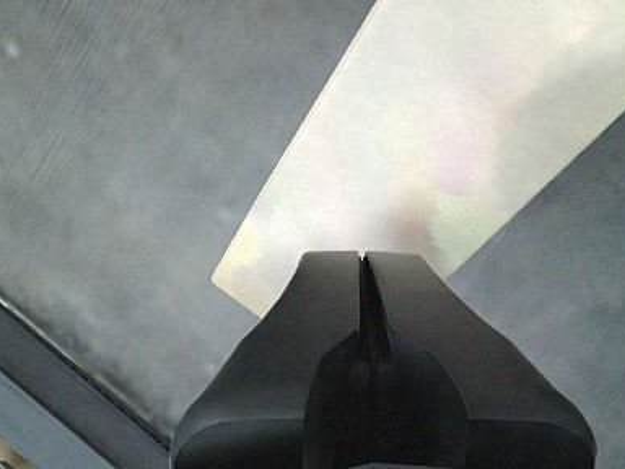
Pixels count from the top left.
Query: What's the camera depth reading for the point at column 471, row 251?
[A] 9.4 in
[B] 6.3 in
Result: A
Query: i need the depth for the point at column 100, row 49
[A] 40.3 in
[B] 19.9 in
Result: B
Query: Who is nearer to the camera, the point at column 168, row 62 or the point at column 534, row 87?
[A] the point at column 534, row 87
[B] the point at column 168, row 62
Result: A
Query: How far away does the point at column 116, row 199 sit from the point where this was shot?
[A] 50.7 in
[B] 109.8 in
[C] 23.4 in
[D] 237.8 in
Result: C
Query: Report the depth value at the point at column 396, row 328.
[A] 6.1 in
[B] 1.6 in
[C] 11.9 in
[D] 3.2 in
Result: A
Query: Any idea how far the point at column 396, row 328 is from the point at column 471, row 251?
[A] 3.5 in
[B] 4.9 in
Result: A
Query: Please report the distance between the lens and the point at column 166, row 158.
[A] 21.3 in
[B] 10.4 in
Result: A
